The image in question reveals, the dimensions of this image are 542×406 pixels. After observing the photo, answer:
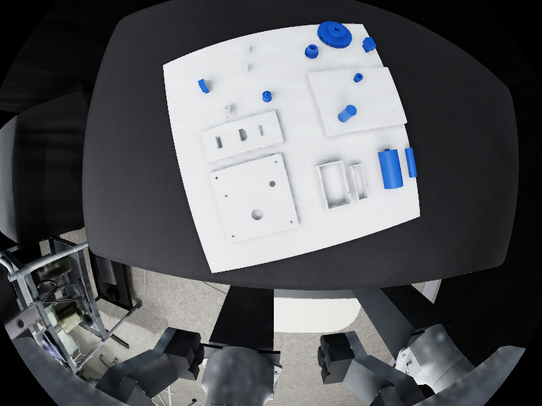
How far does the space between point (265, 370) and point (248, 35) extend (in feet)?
2.080

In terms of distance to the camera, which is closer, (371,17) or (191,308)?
(371,17)

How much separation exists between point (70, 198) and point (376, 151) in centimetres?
140.5

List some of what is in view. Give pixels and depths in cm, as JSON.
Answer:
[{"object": "cart", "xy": [70, 286], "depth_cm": 75.2}, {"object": "large blue cylinder", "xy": [389, 168], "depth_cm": 26.2}]

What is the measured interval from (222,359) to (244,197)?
33.3 centimetres

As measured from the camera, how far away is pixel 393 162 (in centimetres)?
25.7

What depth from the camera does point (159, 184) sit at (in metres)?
0.306

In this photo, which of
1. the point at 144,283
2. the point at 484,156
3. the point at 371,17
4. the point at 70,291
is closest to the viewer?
the point at 371,17

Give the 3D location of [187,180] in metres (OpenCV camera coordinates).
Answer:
(-0.131, -0.036, 0.298)

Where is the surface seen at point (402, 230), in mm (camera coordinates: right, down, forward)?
(237, 50, 310)

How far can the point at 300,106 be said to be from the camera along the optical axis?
11.05 inches

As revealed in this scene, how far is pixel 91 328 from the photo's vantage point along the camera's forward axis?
782 millimetres

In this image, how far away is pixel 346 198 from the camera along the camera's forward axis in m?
0.294

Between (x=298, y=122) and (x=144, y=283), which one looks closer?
(x=298, y=122)

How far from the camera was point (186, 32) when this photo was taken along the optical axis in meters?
0.266

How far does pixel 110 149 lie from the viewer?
11.75 inches

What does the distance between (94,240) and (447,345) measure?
86.2 centimetres

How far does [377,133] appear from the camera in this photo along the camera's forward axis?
11.15 inches
